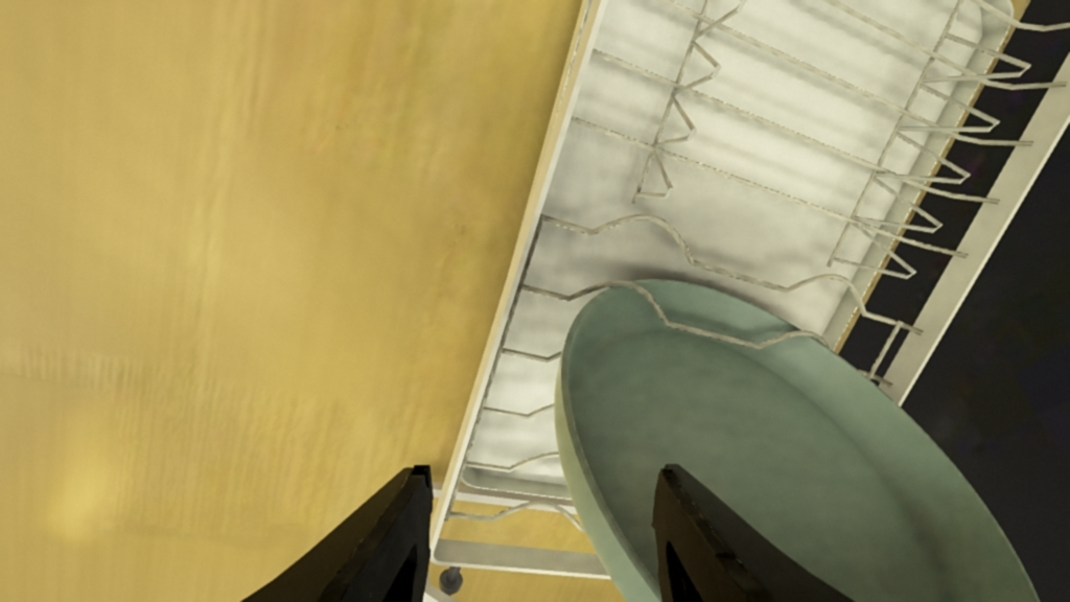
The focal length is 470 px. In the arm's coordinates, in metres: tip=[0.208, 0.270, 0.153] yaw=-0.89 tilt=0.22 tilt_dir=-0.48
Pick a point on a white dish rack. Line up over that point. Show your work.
White dish rack: at (1017, 174)
Going straight down, the gripper lands at: (476, 255)
Gap right in the picture ≈ 0.272 m
Gap up in the picture ≈ 0.045 m
Picture right, in the arm's axes = (cos(yaw), sin(yaw)) = (cos(-0.89), sin(-0.89)) = (0.629, -0.777)
Picture up, in the arm's axes = (-sin(yaw), cos(yaw)) = (0.777, 0.629)
Move = gap right × picture right + gap up × picture up = 0.272 × (0.629, -0.777) + 0.045 × (0.777, 0.629) = (0.206, -0.183) m
Target = tip + move = (0.208, 0.270) + (0.206, -0.183) = (0.414, 0.087) m
Distance to move = √(0.206² + (-0.183)²) = 0.276 m
Lined up before the move (within 0.02 m)? 0.276 ≥ 0.02, so no
